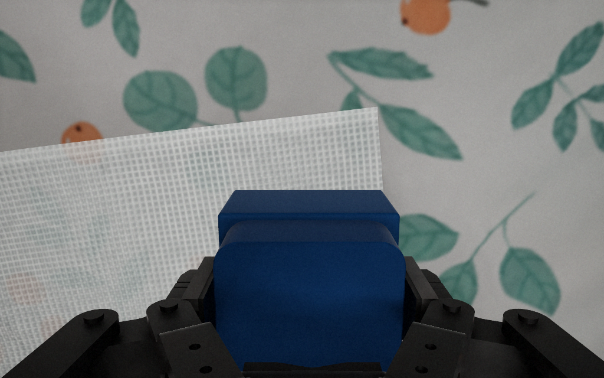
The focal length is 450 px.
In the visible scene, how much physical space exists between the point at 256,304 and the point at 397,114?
0.404 feet

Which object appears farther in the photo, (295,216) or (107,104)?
(107,104)

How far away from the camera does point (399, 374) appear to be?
8.8 cm

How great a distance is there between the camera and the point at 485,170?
0.23m

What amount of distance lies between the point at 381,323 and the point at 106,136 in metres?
0.16

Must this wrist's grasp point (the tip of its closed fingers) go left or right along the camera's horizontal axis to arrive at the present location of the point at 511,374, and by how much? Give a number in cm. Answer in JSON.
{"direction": "right", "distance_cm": 5.2}

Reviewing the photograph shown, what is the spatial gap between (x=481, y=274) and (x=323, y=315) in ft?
0.44

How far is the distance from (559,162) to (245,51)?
0.16 meters

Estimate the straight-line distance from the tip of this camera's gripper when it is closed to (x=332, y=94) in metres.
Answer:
0.09

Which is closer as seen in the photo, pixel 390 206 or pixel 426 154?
pixel 390 206

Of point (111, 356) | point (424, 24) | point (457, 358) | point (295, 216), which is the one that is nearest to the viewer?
point (457, 358)

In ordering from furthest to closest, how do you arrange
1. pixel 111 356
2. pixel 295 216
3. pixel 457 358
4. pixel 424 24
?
pixel 424 24 → pixel 295 216 → pixel 111 356 → pixel 457 358

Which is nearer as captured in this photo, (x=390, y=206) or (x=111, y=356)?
(x=111, y=356)

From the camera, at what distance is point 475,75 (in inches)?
8.44

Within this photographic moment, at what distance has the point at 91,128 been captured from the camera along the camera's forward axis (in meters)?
0.22

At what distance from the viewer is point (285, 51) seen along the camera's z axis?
0.696ft

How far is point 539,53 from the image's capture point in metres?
0.21

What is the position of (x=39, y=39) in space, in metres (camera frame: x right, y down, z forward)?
(-0.122, -0.069, 0.211)

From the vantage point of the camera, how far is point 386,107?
0.22 m

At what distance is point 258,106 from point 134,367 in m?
0.13

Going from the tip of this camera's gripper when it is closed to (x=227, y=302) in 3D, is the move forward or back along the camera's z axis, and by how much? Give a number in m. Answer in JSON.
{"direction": "back", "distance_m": 0.031}

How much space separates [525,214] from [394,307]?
128mm

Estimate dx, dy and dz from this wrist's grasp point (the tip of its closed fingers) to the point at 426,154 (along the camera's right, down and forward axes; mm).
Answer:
(59, -52, 54)

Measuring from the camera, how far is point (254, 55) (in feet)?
0.70

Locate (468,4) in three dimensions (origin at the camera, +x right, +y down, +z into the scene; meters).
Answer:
(0.076, -0.084, 0.207)

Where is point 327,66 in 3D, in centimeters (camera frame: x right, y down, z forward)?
(1.2, -5.8, 21.4)

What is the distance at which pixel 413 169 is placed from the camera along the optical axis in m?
0.23
